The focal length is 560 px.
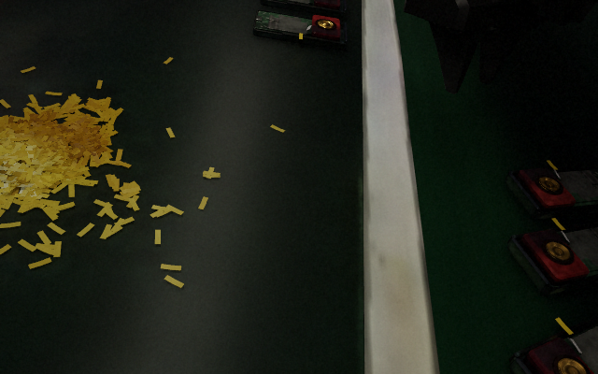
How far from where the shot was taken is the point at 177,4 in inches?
27.02

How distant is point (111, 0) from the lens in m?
0.67

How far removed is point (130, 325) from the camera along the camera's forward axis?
14.03 inches

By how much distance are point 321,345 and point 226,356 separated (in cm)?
6.3

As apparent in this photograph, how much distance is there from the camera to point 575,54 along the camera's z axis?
778 millimetres

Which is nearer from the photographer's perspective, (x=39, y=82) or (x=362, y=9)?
(x=39, y=82)

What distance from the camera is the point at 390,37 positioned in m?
0.71

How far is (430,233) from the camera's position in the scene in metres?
0.47

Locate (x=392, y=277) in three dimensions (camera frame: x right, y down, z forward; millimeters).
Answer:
(70, 68, 421)

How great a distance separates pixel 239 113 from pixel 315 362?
267 mm

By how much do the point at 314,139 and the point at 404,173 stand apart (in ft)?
0.29

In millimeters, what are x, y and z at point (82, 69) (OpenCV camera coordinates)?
(-213, -115, 553)

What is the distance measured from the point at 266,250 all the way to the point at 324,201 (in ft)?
0.25

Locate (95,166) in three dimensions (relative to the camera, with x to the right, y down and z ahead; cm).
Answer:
(-16.5, -1.6, 45.6)

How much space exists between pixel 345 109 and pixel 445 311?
24.5 cm

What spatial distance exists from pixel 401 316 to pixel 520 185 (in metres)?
0.20

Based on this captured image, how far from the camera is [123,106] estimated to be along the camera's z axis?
52.1cm

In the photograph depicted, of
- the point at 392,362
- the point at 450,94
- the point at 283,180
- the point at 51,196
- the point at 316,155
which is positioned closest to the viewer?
the point at 392,362

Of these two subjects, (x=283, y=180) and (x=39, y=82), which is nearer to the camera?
(x=283, y=180)

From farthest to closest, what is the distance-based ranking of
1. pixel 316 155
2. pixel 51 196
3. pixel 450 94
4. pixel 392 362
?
pixel 450 94 → pixel 316 155 → pixel 51 196 → pixel 392 362

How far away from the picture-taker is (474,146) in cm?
57.4

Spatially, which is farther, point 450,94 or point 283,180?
point 450,94

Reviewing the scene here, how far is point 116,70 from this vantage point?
56.1 cm
